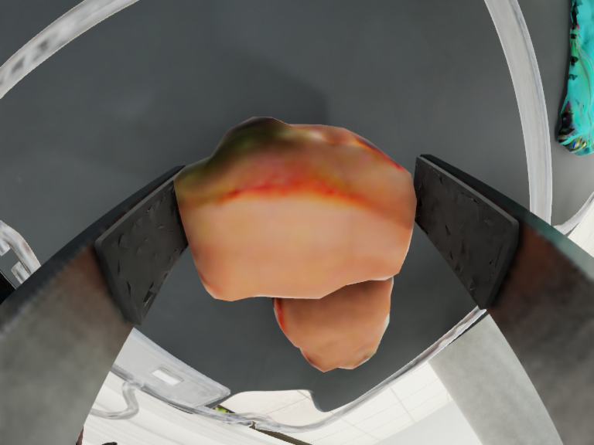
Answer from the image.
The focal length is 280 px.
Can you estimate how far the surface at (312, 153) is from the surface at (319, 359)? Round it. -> around 5 inches
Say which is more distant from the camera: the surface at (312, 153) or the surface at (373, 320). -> the surface at (373, 320)
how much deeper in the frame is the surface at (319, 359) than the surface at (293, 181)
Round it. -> around 3 inches
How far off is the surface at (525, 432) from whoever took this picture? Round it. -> around 8 inches
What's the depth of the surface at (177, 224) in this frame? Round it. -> around 3 inches
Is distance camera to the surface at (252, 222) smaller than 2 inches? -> no
